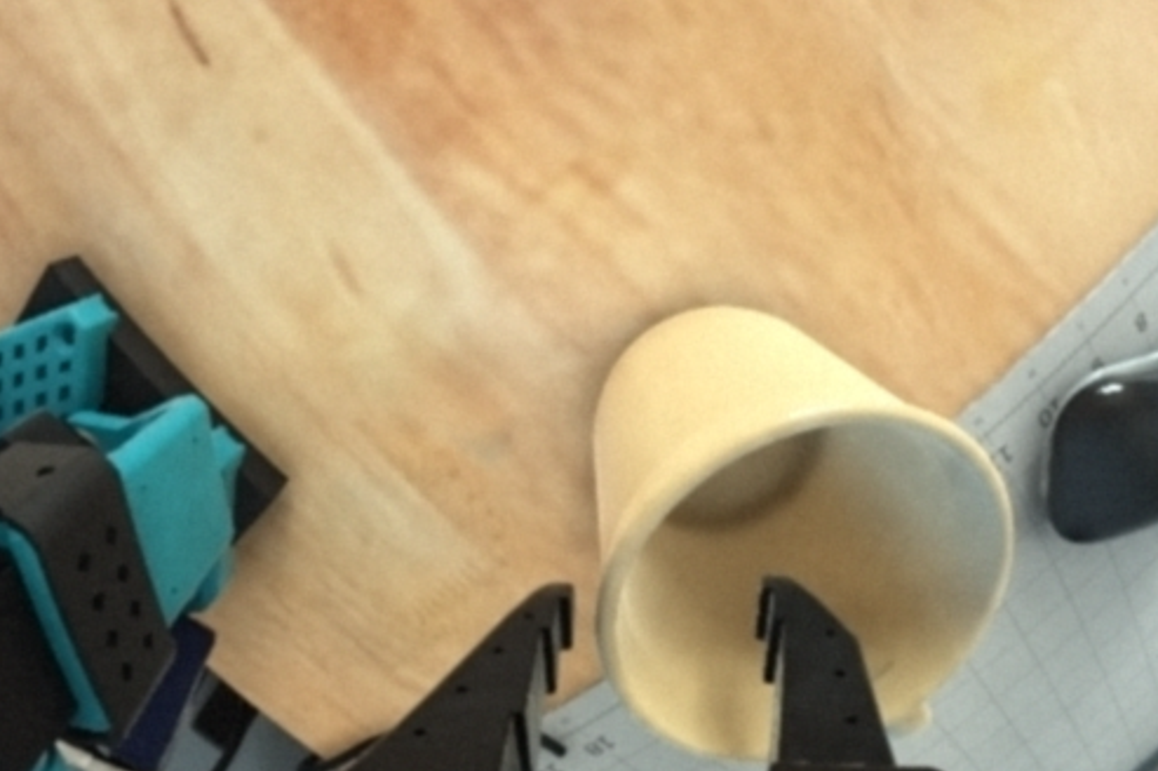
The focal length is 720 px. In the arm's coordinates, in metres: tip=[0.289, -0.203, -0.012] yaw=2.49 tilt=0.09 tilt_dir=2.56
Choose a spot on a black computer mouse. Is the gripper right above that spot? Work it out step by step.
Black computer mouse: pixel (1107, 433)
Where the gripper would land: (623, 422)
Error right in the image ≈ 0.160 m
Error up in the image ≈ -0.009 m
Image right, in the arm's axes = (cos(yaw), sin(yaw)) = (cos(2.49), sin(2.49)) = (-0.795, 0.606)
Image up, in the arm's axes = (-sin(yaw), cos(yaw)) = (-0.606, -0.795)
Move = error right * image right + error up * image up = 0.160 * (-0.795, 0.606) + (-0.009) * (-0.606, -0.795) = (-0.122, 0.104) m
Goal = tip + move = (0.289, -0.203) + (-0.122, 0.104) = (0.167, -0.099) m
Length of the move = sqrt((-0.122)^2 + 0.104^2) = 0.160 m
Lined up (within 0.02 m)? 0.160 >= 0.02, so no
